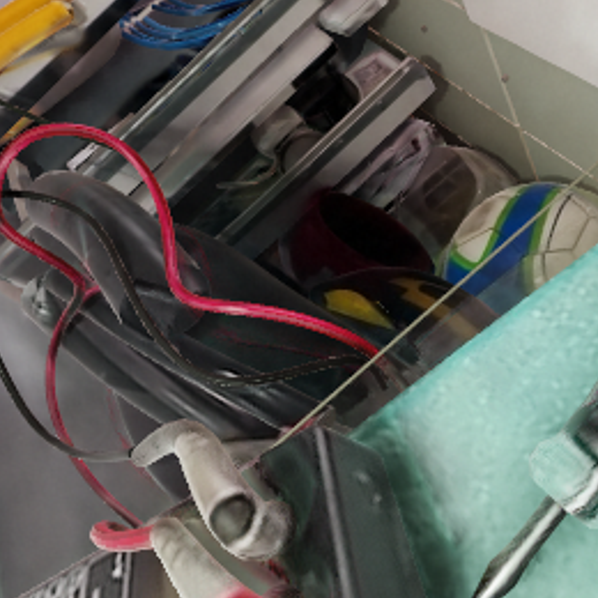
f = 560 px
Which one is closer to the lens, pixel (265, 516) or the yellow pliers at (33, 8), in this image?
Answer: pixel (265, 516)
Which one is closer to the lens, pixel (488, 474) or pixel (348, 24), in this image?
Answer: pixel (488, 474)
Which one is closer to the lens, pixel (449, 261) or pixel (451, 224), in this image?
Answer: pixel (449, 261)
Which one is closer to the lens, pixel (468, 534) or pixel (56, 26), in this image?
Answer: pixel (468, 534)
